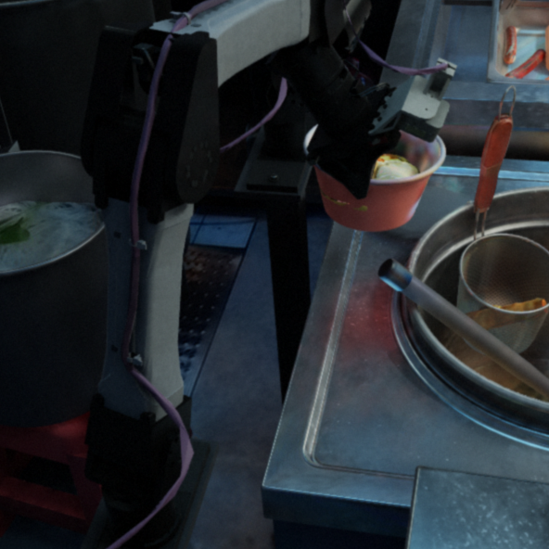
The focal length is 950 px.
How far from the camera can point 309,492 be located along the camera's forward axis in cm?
94.9

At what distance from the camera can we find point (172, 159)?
0.71m

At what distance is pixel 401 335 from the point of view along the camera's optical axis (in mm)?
1122

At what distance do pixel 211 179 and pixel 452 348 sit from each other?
0.72 metres

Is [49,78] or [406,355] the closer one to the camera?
[406,355]

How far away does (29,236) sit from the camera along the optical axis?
1.65m

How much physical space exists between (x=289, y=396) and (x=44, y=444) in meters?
0.76

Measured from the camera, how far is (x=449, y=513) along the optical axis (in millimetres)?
790

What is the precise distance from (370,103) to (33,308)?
27.89 inches

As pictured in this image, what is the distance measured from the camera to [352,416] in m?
1.03

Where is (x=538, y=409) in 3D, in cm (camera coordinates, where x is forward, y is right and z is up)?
(97.6, 27.0, -13.8)

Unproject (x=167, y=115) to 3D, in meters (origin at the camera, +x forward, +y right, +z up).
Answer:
(0.709, -0.080, 0.118)

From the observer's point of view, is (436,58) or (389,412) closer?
(389,412)

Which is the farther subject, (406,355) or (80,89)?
(80,89)

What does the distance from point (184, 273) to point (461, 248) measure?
1176mm

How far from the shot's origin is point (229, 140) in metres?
2.77

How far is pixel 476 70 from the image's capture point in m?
1.82
